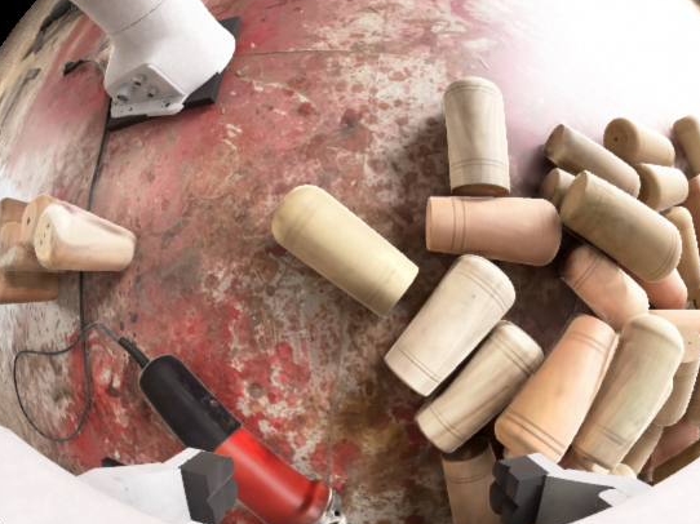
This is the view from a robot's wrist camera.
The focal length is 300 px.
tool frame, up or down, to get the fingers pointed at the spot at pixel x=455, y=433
down

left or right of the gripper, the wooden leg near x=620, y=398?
right

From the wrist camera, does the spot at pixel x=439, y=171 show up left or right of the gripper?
right

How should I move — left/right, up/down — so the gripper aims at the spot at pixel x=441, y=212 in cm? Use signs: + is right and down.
+6.4, -14.6

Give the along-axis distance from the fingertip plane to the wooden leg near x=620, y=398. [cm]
9.5

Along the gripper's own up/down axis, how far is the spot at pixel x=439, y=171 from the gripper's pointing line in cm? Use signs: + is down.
-21.2

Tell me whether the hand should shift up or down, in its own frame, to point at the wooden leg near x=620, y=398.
down

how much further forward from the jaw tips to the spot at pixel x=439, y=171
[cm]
20.5

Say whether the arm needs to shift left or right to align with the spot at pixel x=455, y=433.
right

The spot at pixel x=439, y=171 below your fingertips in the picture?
no

